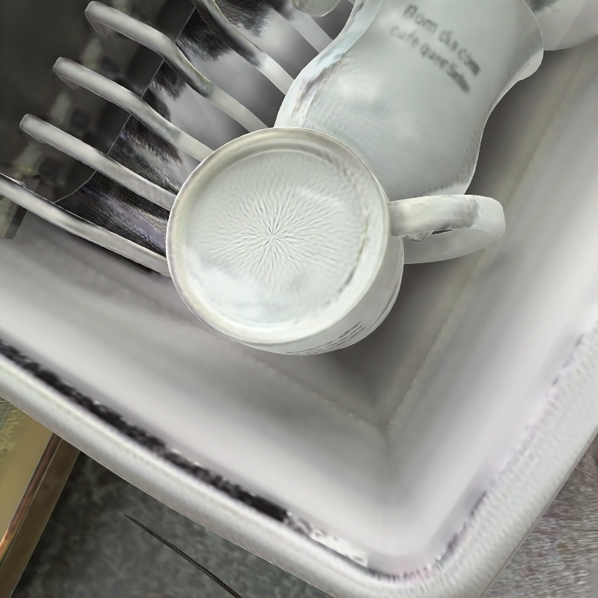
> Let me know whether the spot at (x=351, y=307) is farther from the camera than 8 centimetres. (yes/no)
Yes
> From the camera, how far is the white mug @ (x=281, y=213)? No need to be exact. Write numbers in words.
Nineteen centimetres
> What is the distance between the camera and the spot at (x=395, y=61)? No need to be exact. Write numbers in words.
Twenty-one centimetres
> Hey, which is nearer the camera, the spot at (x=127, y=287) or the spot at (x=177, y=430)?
The spot at (x=177, y=430)
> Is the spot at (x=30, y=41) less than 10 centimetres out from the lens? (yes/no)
No
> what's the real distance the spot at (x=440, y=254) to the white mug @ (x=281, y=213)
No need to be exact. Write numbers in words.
Nine centimetres
